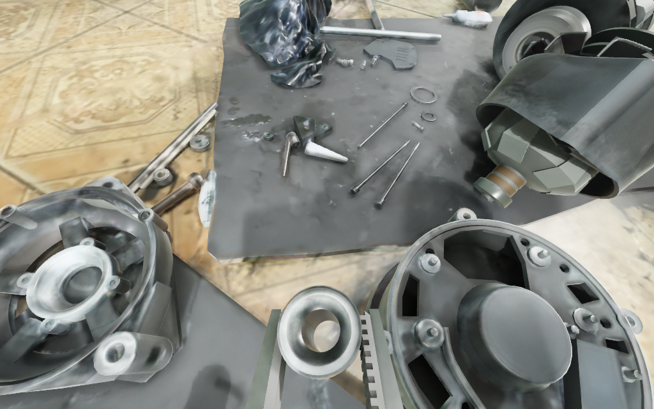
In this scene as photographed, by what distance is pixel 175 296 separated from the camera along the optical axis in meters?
0.207

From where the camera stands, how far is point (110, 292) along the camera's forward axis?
204mm

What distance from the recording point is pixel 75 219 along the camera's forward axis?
0.229 meters

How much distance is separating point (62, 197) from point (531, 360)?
0.325 m

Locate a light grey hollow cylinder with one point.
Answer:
(334, 361)

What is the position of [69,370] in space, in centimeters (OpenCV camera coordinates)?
(-15.1, 9.8, 15.9)

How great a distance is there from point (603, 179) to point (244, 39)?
46.5 cm

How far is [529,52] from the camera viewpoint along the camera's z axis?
0.248m

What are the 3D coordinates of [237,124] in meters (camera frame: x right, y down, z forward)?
(-0.105, -0.095, 0.320)

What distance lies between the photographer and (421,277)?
14.6 cm

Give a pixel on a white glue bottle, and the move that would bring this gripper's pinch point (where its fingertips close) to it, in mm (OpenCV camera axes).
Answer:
[480, 21], offset (265, -361, 360)

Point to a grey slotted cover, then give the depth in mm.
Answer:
[408, 60], 402 mm

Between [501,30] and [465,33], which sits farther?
[465,33]

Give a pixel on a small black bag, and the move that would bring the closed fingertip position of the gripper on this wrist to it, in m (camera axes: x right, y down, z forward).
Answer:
(301, 79), offset (-0.033, -0.211, 0.252)

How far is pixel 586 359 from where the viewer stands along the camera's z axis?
0.396 feet

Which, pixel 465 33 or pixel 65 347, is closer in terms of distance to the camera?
pixel 65 347

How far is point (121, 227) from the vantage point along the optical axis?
0.235 metres

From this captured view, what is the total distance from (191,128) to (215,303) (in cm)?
20.2

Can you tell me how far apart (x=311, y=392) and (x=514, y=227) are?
0.556 ft

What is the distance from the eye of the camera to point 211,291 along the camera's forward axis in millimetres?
217

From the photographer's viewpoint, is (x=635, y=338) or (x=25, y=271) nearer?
(x=635, y=338)
